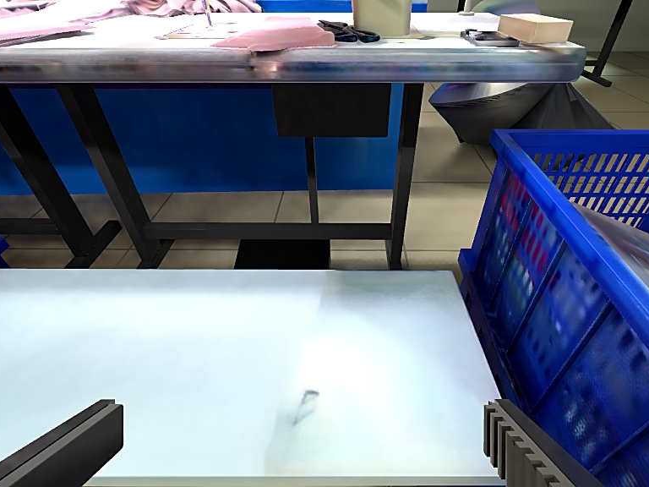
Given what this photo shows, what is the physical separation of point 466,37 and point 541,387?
572 millimetres

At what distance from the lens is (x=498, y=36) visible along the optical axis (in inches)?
23.10

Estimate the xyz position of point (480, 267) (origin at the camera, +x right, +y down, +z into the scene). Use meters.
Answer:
(0.334, 0.051, 0.717)

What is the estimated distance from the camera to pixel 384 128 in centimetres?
85.4

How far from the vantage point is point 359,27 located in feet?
2.063

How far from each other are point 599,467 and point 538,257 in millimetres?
260

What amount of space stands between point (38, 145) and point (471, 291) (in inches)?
49.41

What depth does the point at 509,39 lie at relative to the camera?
560 millimetres

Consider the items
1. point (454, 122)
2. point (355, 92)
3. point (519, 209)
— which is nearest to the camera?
point (519, 209)

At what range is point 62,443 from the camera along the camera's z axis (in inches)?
2.94

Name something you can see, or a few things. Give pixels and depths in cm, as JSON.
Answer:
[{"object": "small beige box", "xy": [537, 32], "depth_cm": 53.7}, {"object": "pink panel", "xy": [310, 33], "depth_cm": 60.7}, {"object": "blue basket", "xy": [627, 352], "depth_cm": 32.7}]

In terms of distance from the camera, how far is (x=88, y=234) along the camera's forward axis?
1262mm

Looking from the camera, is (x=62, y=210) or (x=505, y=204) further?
(x=62, y=210)

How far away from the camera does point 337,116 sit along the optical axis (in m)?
0.843

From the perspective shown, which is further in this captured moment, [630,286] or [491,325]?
[491,325]

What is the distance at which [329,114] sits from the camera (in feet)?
2.760

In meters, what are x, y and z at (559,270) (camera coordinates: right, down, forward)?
(0.313, 0.035, 0.441)

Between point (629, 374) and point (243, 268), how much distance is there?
96.2cm
